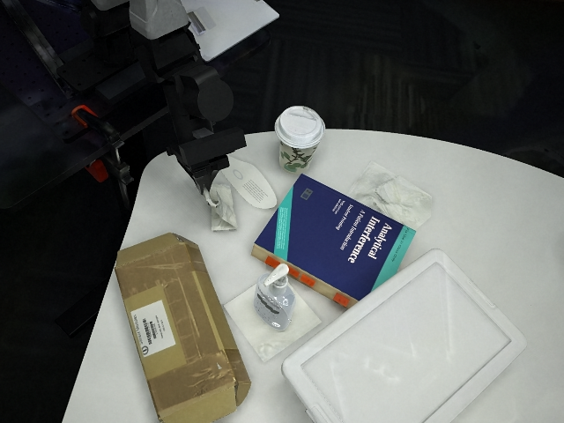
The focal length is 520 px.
Q1. From the camera's point of view, which is nearer: the white napkin located at (224,219) or pixel (323,147)? Return JSON.
A1. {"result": "white napkin located at (224,219)"}

Q2. How far does the blue book located at (335,242) lie from the point of view of this shot? Measure in cm. No need to be exact. Return JSON.
A2. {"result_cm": 93}

Q3. Give the depth of the pale paper located at (299,322) relative to the camera. Measure in cm. No need to be exact. Return JSON.
A3. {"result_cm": 89}

